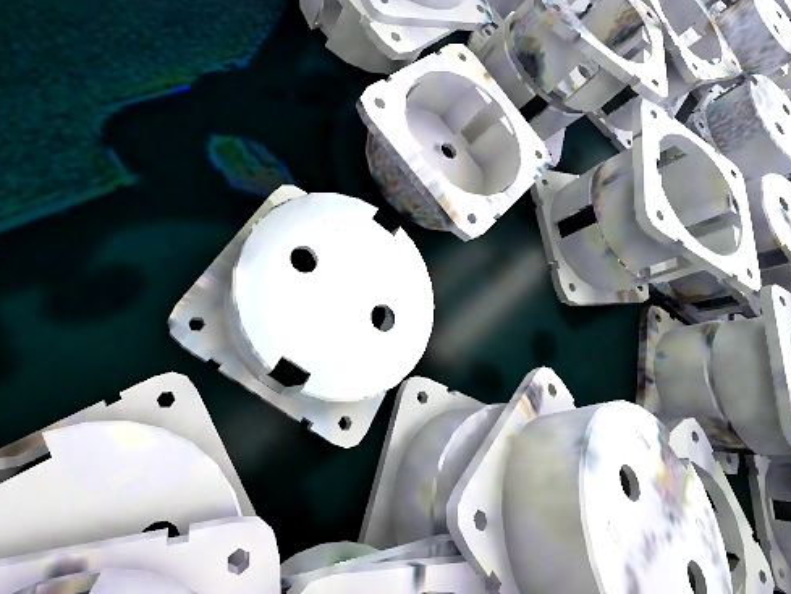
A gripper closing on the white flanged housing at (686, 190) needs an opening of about 51 millimeters.
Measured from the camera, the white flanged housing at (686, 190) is 138 millimeters away.
